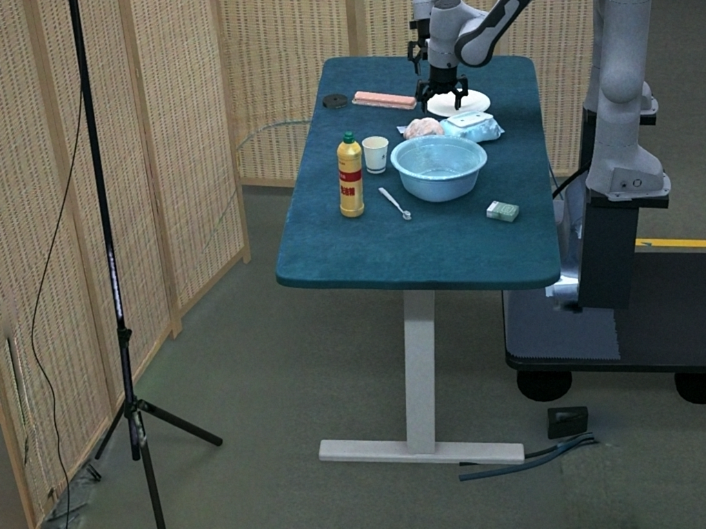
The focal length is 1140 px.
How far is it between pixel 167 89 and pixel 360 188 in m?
0.895

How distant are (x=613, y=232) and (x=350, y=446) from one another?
0.987m

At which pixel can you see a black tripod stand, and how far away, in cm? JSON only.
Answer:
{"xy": [124, 338], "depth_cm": 298.3}

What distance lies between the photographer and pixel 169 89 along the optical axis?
11.761 ft

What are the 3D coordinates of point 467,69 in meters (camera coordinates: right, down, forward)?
(0.384, -0.655, 3.837)

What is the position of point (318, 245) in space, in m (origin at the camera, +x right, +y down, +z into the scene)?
(-0.088, -0.049, 2.934)

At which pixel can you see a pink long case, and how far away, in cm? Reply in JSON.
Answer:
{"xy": [374, 100], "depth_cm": 362.0}

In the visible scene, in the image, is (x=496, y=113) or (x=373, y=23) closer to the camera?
(x=496, y=113)

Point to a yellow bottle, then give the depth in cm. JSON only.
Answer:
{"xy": [347, 157], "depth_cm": 294.6}

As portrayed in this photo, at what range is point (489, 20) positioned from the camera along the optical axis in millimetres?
2876

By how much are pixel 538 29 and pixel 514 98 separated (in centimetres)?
79.5

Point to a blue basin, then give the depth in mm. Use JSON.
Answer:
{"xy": [436, 169], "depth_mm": 3248}

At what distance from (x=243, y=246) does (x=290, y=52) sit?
770 millimetres

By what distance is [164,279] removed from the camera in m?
3.767

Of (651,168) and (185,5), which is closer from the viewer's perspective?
(651,168)

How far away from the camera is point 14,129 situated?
276.2cm

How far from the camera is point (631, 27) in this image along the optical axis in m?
2.800

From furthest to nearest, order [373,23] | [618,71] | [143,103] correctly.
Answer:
[373,23] > [143,103] > [618,71]

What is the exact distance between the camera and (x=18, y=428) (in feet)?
9.659

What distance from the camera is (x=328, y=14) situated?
4.228 metres

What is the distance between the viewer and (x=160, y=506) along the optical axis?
3092mm

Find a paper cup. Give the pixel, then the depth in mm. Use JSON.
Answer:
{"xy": [379, 148], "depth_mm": 3194}
